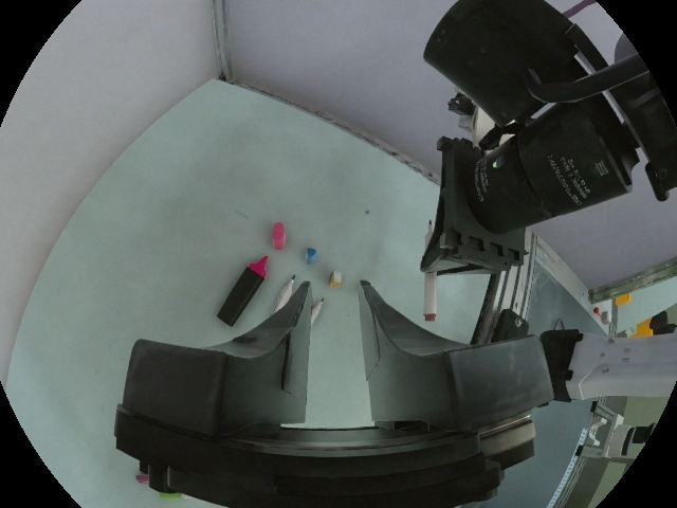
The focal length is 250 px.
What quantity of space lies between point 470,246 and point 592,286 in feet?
2.042

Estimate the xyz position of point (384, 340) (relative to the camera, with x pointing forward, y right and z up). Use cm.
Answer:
(7.8, 1.5, -2.9)

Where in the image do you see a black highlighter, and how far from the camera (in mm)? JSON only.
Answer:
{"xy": [246, 277], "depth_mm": 290}

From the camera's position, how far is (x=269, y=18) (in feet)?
1.031

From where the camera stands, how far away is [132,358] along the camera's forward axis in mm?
32

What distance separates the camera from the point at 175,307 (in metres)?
0.273

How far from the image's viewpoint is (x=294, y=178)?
0.366 meters

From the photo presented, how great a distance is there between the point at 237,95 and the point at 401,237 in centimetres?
42.9

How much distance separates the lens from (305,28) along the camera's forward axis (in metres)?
0.316

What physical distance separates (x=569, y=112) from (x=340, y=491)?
143 millimetres

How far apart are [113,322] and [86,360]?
93mm

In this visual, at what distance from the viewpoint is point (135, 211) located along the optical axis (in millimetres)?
301

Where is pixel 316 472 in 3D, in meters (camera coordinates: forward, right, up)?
(0.022, -0.003, -0.027)

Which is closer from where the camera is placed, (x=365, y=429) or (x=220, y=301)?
(x=365, y=429)

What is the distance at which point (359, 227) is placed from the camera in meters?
0.357

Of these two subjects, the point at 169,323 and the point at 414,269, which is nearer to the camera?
the point at 169,323

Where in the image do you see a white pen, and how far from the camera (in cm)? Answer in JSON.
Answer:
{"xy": [428, 315], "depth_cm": 22.0}

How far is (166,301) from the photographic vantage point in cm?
27.3

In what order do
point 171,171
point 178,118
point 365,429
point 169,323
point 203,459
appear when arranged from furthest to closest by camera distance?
point 178,118
point 171,171
point 169,323
point 365,429
point 203,459
